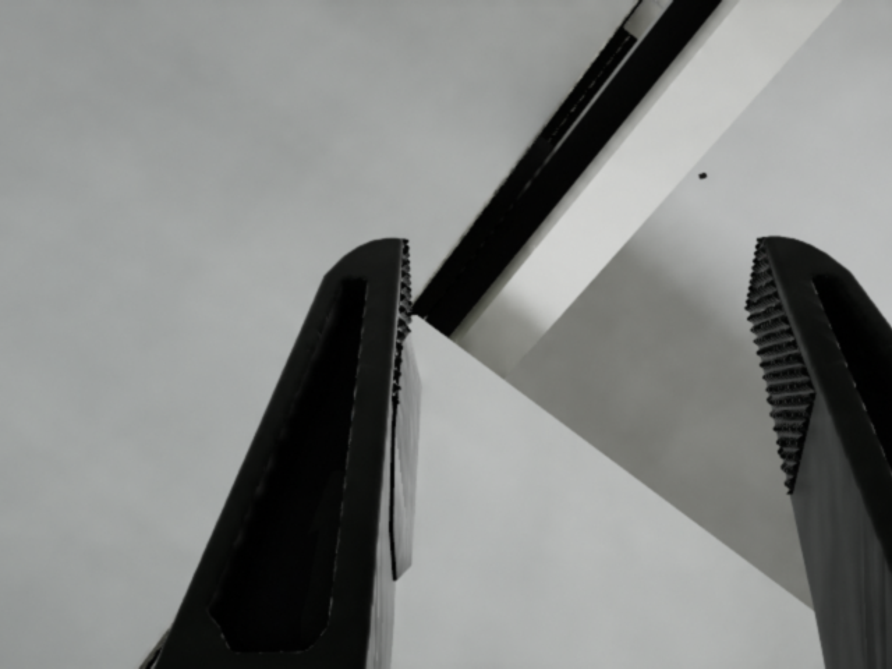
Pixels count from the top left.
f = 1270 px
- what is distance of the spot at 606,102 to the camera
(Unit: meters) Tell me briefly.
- Looking through the camera, the spot at 606,102 is about 0.378 meters away.
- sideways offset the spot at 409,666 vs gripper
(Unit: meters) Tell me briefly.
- Relative to the jaws, the side-to-side position of the spot at 409,666 is 0.027 meters left.
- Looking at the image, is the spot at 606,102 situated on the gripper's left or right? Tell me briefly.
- The side of the gripper that the spot at 606,102 is on is the right.
